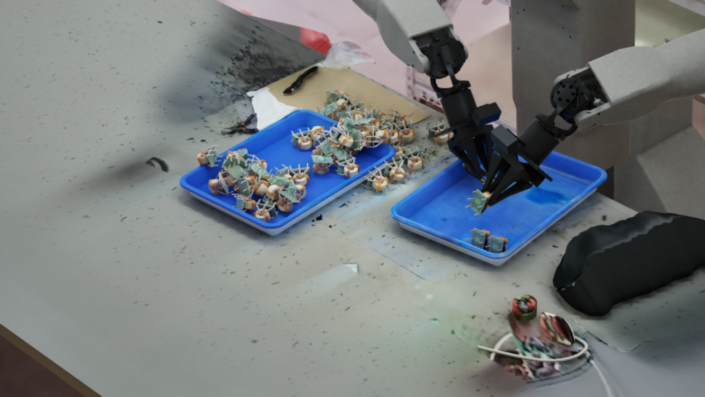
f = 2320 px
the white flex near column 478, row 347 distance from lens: 12.1 ft.
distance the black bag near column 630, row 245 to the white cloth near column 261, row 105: 2.9 ft.
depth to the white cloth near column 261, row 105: 14.2 ft.
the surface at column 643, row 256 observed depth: 12.4 ft.
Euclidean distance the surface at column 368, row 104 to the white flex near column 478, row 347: 2.6 ft.
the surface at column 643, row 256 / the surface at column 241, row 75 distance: 3.4 ft.
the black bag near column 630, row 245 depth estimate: 12.4 ft.
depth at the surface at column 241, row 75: 14.6 ft.
